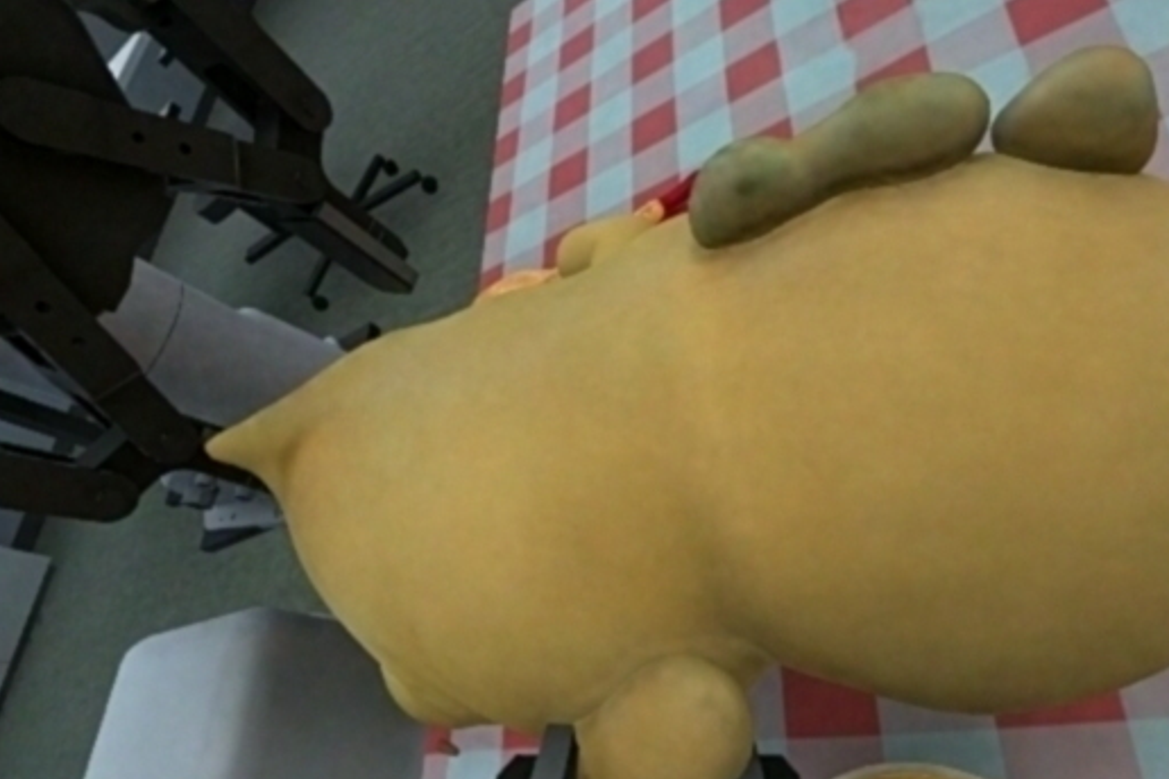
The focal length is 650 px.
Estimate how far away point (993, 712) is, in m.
0.099
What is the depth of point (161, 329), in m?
0.438
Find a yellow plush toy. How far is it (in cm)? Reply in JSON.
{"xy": [997, 354], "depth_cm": 7.9}
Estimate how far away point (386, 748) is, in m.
0.547
